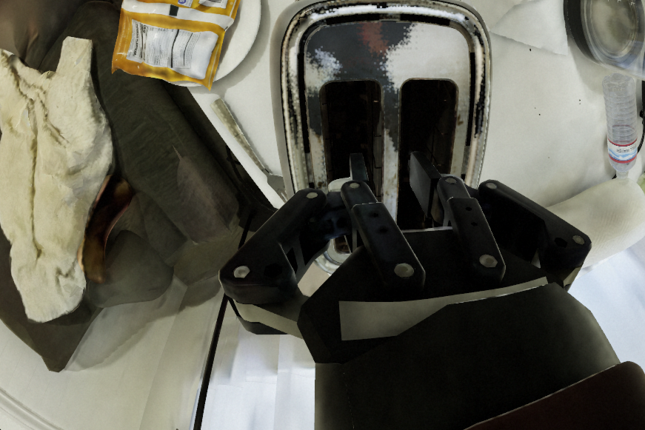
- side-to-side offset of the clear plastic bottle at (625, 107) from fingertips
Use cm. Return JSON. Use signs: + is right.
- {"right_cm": 40.5}
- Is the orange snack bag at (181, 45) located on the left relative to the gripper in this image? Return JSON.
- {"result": true}
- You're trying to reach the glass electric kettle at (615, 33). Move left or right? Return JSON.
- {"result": "right"}
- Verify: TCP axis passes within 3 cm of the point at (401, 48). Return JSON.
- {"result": false}
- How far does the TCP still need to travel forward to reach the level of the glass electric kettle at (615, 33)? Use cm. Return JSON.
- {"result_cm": 8.9}
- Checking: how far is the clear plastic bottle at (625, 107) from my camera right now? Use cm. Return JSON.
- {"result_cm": 27.9}
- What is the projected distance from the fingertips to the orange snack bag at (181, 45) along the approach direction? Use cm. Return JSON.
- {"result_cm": 16.5}
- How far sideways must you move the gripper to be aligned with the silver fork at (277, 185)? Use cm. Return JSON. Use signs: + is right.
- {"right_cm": -10.9}
